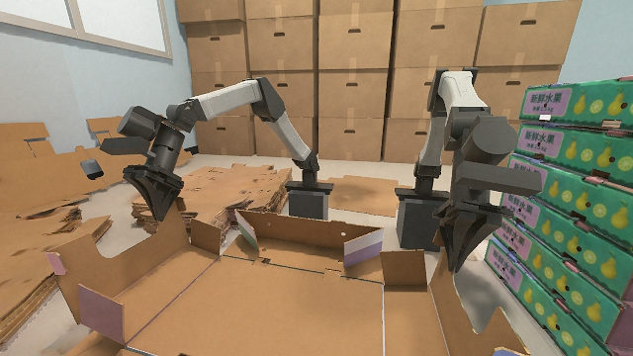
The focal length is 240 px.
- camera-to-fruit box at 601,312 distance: 0.5 metres
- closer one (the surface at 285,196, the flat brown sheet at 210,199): the flat brown sheet at 210,199
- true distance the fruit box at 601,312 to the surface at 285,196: 1.1 metres
